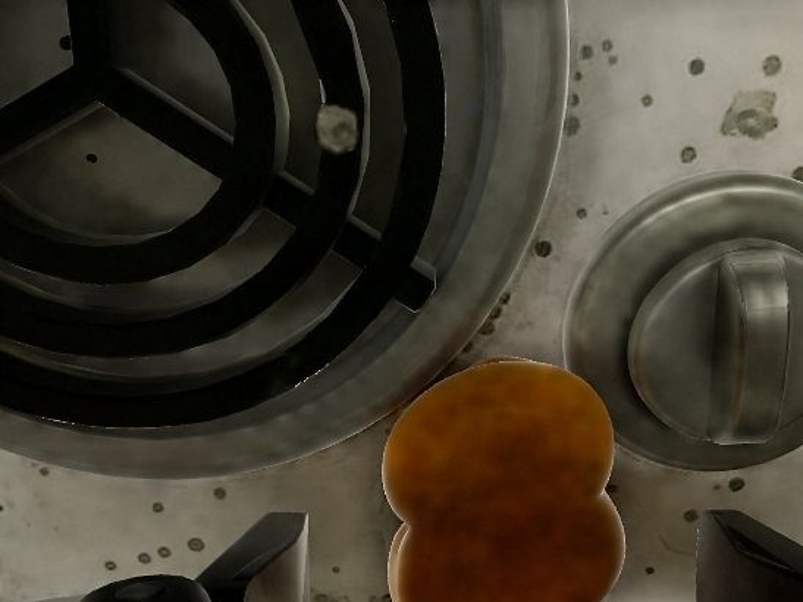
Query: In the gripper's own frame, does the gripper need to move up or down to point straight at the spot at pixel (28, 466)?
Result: up
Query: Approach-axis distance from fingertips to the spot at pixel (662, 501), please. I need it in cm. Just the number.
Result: 2.0
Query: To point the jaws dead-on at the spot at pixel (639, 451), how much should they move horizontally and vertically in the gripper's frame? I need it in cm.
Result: 2.6 right, then 1.6 up
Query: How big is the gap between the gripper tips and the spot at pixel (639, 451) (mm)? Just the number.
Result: 33
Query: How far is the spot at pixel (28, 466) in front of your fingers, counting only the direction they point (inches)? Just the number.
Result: 0.7
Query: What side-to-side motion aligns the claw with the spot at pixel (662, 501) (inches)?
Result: 1.3 right
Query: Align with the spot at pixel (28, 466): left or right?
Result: left
